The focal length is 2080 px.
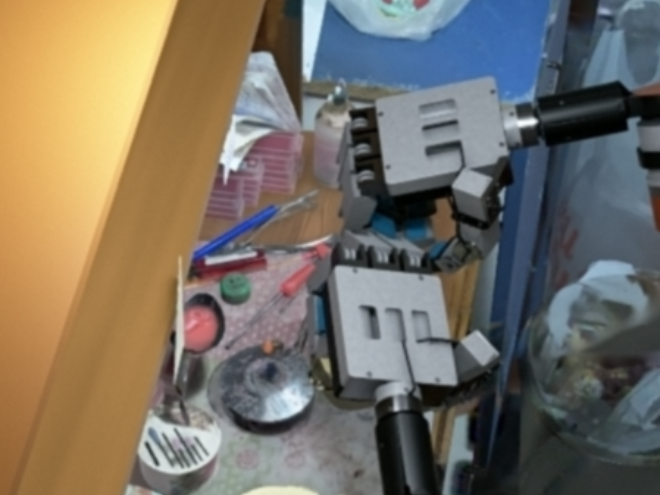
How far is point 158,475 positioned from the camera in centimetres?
191.7

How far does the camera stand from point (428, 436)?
1.74 meters

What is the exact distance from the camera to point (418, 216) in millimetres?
1981

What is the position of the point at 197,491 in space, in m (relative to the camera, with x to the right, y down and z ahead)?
(-0.123, 0.227, 1.942)

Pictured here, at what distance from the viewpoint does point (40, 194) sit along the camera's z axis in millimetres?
1409

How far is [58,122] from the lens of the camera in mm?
1452

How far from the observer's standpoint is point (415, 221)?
1.97 meters

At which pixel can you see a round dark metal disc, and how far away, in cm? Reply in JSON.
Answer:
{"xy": [252, 376], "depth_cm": 198.7}

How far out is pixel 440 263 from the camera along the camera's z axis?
1.94 meters

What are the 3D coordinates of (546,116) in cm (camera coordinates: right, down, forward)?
(19.5, -11.8, 187.6)

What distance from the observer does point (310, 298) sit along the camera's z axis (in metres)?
1.88
